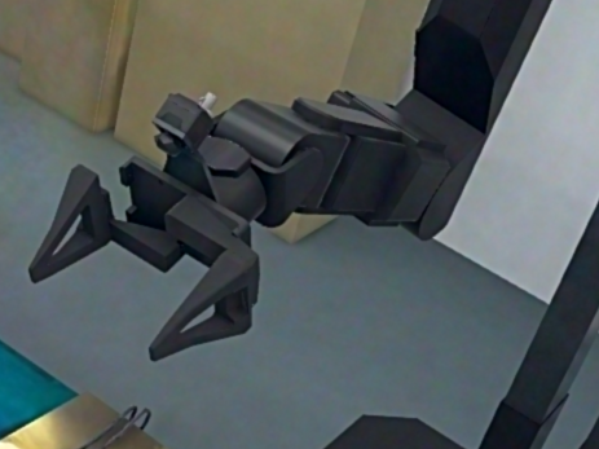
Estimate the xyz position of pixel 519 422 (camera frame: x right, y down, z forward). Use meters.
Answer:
(0.232, 0.208, 1.230)

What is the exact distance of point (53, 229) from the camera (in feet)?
2.53

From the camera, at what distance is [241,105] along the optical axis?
837 millimetres

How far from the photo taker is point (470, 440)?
211.7 centimetres

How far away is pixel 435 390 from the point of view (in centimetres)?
221.8

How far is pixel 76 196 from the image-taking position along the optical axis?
779 mm

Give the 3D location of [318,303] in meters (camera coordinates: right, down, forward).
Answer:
(0.039, 0.158, 2.361)

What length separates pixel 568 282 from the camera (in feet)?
3.77

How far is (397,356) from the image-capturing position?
2.28 metres

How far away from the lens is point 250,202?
80.3 centimetres

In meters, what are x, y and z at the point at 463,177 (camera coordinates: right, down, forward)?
(0.154, -0.043, 1.116)

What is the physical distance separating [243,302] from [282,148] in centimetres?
11.6

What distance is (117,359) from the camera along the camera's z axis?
2.06 m
